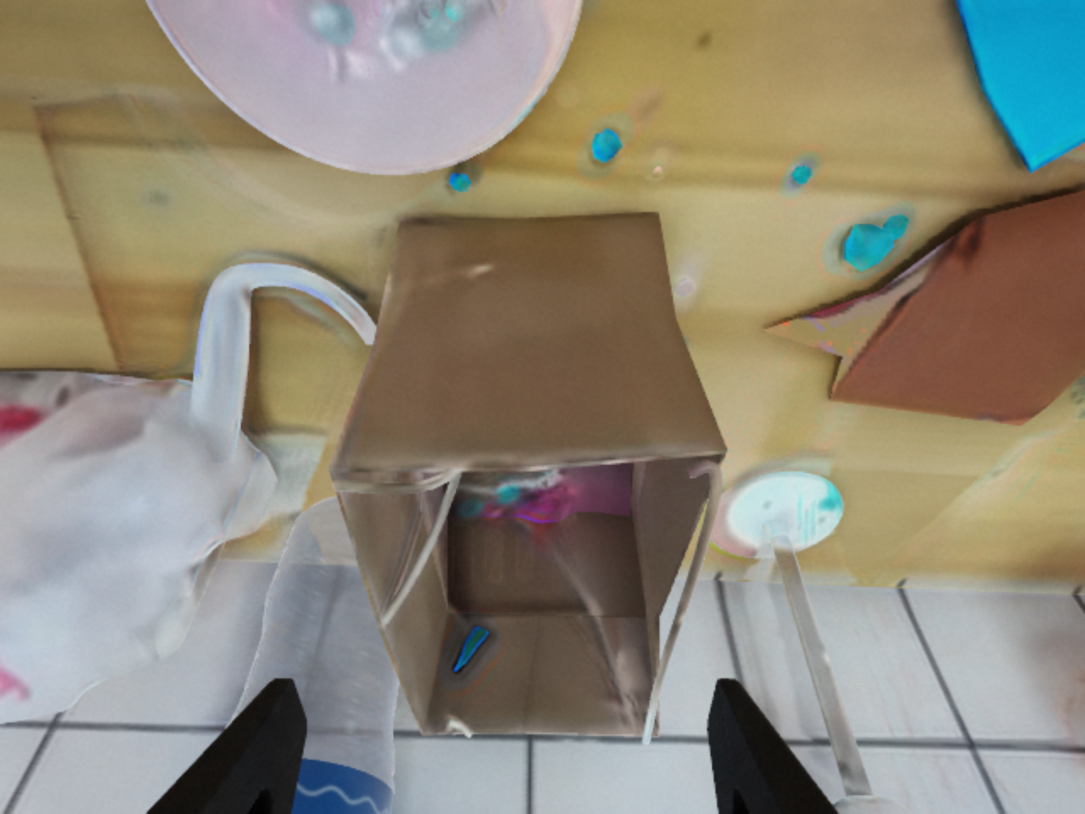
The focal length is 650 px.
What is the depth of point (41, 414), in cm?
22.6
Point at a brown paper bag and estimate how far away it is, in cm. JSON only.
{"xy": [533, 387], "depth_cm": 14.9}
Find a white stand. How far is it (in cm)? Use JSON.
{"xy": [767, 529], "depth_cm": 30.1}
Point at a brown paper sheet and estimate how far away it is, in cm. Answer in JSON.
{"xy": [980, 351], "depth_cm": 23.7}
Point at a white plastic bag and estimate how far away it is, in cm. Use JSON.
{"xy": [100, 568], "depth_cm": 20.9}
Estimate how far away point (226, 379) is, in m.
0.232
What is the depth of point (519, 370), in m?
0.153
